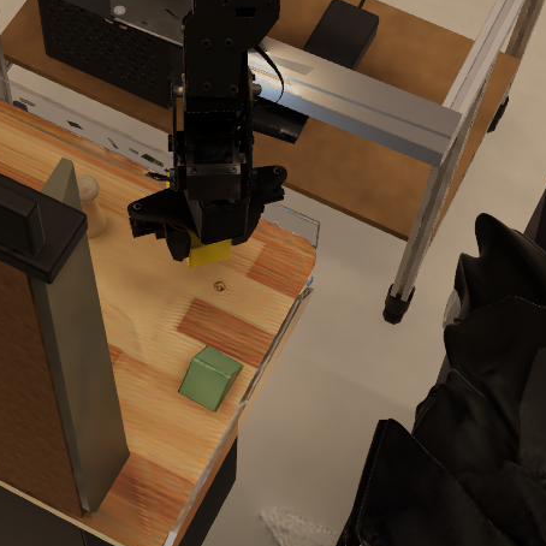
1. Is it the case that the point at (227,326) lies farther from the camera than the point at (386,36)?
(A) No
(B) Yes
A
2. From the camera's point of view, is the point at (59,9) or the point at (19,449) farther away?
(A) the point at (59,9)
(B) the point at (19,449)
A
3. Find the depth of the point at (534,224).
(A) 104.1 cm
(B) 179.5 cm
A
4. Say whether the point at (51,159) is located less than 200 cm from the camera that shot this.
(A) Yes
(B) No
A
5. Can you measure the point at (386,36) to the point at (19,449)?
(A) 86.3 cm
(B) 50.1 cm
A
